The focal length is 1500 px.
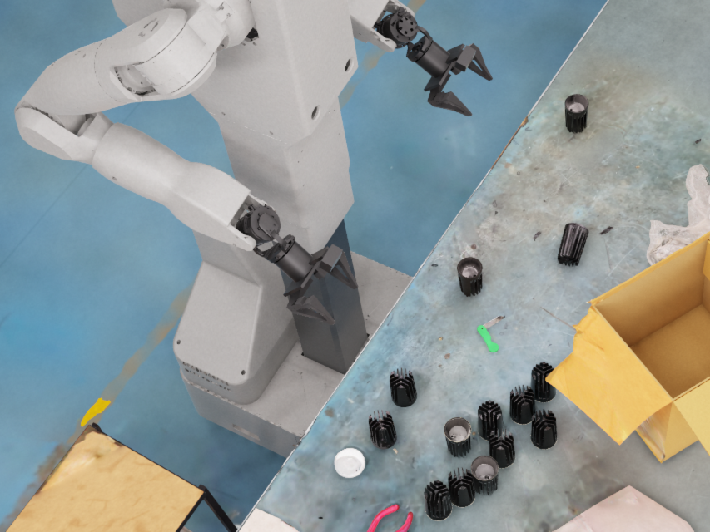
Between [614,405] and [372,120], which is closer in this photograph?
[614,405]

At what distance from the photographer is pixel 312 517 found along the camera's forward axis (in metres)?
2.747

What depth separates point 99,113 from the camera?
2727 mm

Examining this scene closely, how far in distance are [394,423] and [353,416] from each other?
8.1 cm

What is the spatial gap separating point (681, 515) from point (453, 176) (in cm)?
166.7

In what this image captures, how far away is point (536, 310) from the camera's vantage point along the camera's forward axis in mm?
2928

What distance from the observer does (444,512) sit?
2694 millimetres

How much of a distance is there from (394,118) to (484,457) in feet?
5.809

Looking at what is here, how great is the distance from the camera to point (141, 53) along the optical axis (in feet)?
7.769

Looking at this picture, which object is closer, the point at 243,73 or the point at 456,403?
the point at 243,73

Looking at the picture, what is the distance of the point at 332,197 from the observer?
119.77 inches

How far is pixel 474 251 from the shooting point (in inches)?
118.70

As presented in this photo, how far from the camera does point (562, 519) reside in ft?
8.839

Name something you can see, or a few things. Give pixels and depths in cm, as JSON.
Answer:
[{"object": "white cap", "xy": [343, 465], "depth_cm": 279.2}, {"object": "heat sink", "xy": [460, 431], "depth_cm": 274.6}]

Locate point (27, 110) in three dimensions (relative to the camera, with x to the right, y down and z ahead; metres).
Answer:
(-0.585, -0.279, 2.696)

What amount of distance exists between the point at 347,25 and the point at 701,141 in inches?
34.49

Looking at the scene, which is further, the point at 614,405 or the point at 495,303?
the point at 495,303

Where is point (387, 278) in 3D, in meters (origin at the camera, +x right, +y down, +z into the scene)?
(0.080, 0.030, 3.706)
